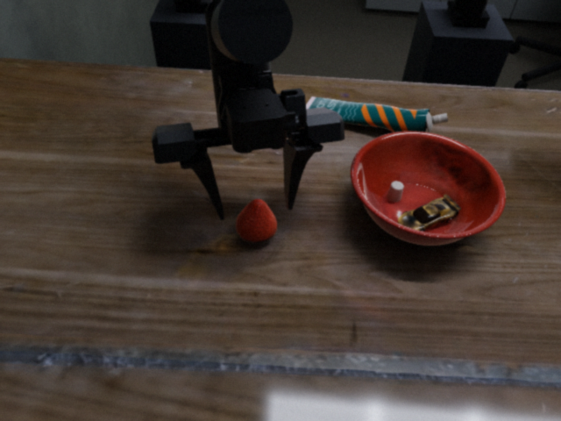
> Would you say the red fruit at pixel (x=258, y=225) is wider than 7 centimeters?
no
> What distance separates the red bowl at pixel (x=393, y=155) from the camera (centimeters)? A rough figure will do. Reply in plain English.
As far as I can tell, the red bowl at pixel (x=393, y=155) is 59 centimeters from the camera.
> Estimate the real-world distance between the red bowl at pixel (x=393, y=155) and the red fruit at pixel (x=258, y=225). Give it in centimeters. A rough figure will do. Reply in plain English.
Measured point to point, the red bowl at pixel (x=393, y=155) and the red fruit at pixel (x=258, y=225) are 19 centimeters apart.
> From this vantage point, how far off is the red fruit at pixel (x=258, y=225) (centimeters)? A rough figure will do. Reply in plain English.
The picture puts the red fruit at pixel (x=258, y=225) at a depth of 51 centimeters.
